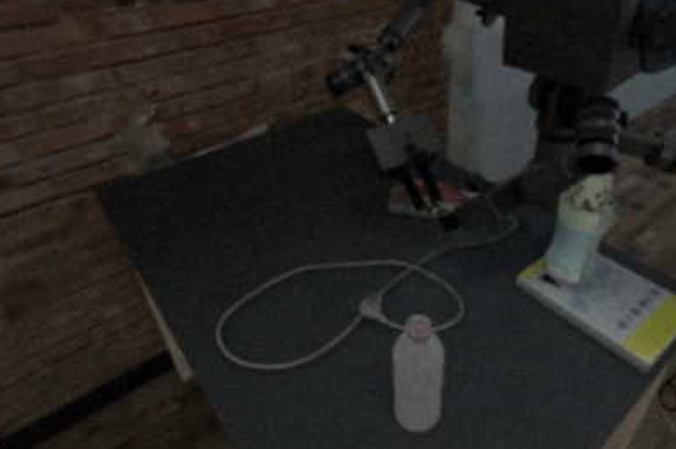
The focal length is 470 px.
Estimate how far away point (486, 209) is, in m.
0.674
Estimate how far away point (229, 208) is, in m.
1.158
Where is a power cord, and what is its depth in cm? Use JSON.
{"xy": [373, 305], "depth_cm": 85.1}
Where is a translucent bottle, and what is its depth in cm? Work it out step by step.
Location: (416, 410)
Edges: (392, 381), (442, 381)
Span in pixels = 442 − 392 = 50 px
Actual span ≈ 6.8 cm
Distance from the camera = focal length × actual span ÷ span in pixels = 470 × 6.8 ÷ 50 = 63.9 cm
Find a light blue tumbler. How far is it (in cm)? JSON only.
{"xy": [580, 249], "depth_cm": 84.2}
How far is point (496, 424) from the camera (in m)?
0.689
